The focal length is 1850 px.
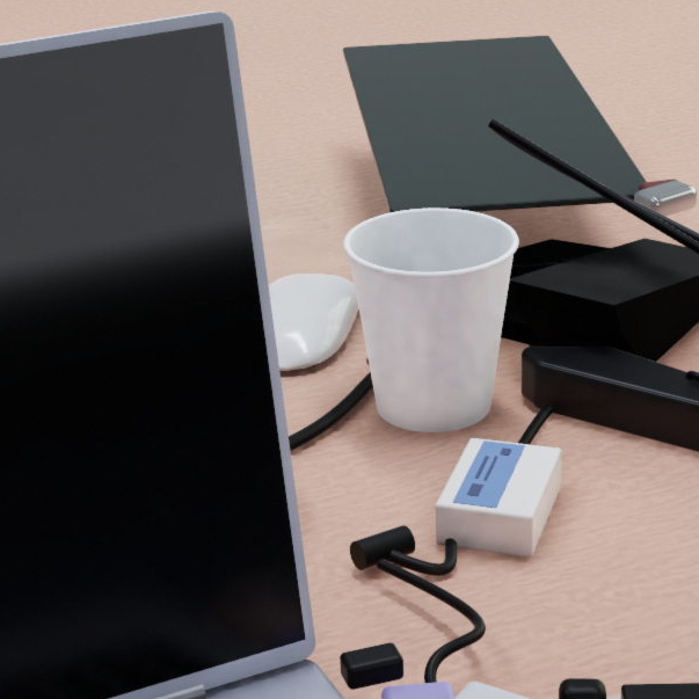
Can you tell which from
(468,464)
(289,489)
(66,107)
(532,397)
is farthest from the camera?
(532,397)

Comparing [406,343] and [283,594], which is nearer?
[283,594]

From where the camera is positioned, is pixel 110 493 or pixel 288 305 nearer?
pixel 110 493

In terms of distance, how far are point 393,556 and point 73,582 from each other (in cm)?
17.6

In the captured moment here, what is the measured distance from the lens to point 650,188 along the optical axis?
928mm

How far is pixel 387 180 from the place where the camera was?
3.234 feet

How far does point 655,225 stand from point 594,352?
6.8 cm

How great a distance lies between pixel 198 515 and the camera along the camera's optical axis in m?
0.646

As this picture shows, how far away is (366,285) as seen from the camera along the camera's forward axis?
33.65 inches

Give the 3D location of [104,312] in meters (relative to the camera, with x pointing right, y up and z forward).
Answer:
(-0.082, 0.012, 0.617)

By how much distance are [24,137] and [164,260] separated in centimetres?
6.4

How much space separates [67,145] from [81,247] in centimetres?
3.4

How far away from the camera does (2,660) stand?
0.626m

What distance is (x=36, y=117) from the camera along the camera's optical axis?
0.594 metres

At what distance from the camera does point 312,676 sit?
0.672 m

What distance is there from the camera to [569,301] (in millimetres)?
900

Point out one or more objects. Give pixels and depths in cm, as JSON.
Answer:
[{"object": "white cup", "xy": [427, 362], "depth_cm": 86.0}, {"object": "thick cable", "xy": [348, 406], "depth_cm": 89.7}, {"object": "small white box", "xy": [512, 515], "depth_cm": 77.2}]

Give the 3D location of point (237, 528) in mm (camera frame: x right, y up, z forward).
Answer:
(-40, -63, 653)
